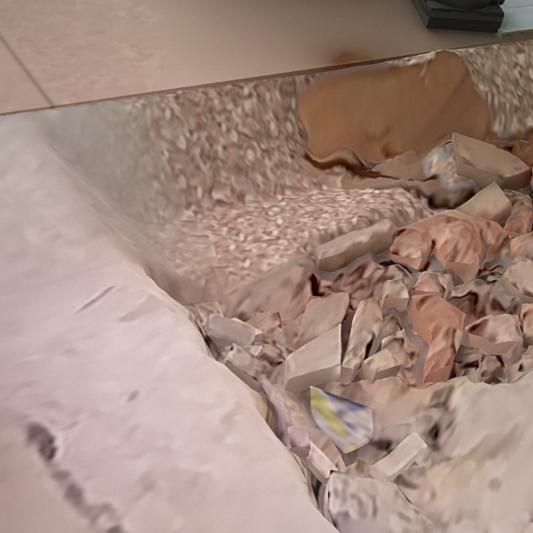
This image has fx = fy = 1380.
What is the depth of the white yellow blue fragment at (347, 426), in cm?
76.4
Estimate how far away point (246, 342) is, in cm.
82.6
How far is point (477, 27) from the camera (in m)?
1.085
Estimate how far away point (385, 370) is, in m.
0.825
